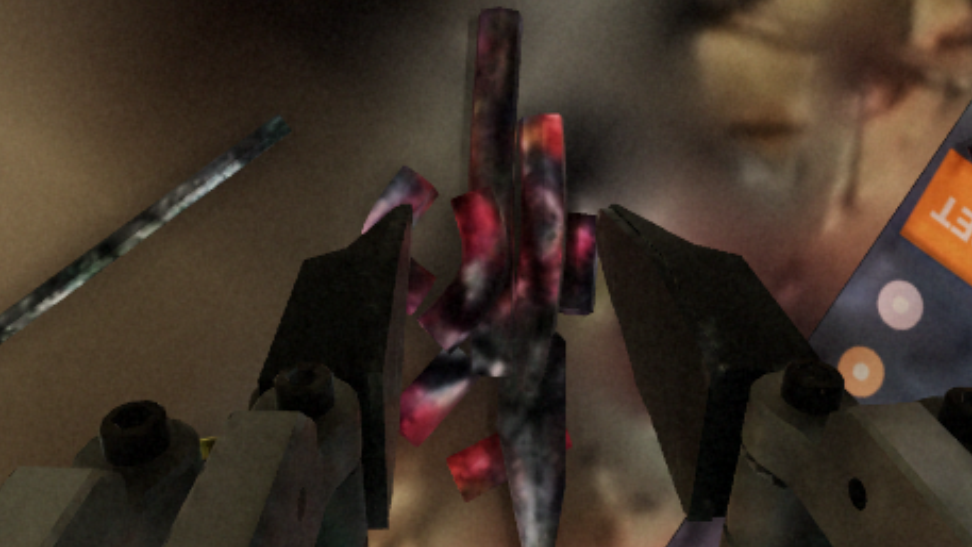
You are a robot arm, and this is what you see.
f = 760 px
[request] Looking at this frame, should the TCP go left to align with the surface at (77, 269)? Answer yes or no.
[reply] yes
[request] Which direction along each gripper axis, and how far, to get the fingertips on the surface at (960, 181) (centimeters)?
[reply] right by 15.5 cm, down by 3.3 cm, forward by 9.8 cm
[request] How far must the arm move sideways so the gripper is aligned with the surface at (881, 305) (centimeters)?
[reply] right by 12.4 cm
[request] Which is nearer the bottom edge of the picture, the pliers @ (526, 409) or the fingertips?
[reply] the pliers @ (526, 409)
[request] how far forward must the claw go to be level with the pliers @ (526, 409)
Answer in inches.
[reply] 1.7 in
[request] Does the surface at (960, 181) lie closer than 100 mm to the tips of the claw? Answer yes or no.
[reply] no
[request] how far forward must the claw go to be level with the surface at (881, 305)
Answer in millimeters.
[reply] 78 mm
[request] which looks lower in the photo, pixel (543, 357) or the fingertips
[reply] pixel (543, 357)
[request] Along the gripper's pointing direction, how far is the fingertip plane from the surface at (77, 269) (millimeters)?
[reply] 62 mm
